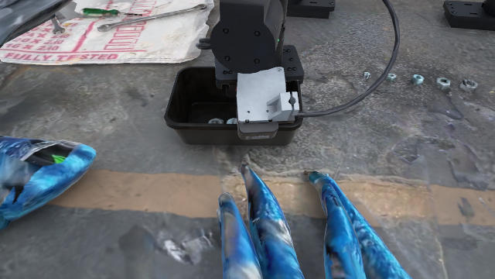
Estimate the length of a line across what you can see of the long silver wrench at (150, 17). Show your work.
True size ≈ 22.8 cm
Edge pixels: (97, 29), (207, 6)
Apparent size = sqrt((207 - 97)^2 + (29 - 6)^2) = 112 px
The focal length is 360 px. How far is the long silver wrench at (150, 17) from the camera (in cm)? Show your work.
Distance = focal length * true size / apparent size = 360 * 22.8 / 112 = 73.3 cm
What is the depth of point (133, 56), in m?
0.64
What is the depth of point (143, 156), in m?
0.47
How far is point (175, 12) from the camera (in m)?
0.75
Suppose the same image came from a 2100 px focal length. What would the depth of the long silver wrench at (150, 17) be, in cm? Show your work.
Distance = focal length * true size / apparent size = 2100 * 22.8 / 112 = 427.5 cm
